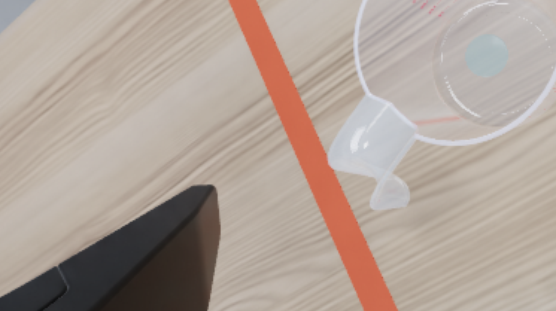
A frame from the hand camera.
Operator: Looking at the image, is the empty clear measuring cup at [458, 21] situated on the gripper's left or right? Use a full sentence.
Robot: Relative to my fingers, the empty clear measuring cup is on my right.
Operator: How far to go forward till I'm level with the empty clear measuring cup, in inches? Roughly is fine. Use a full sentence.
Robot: The approach depth from the fingertips to the empty clear measuring cup is about 9 inches.
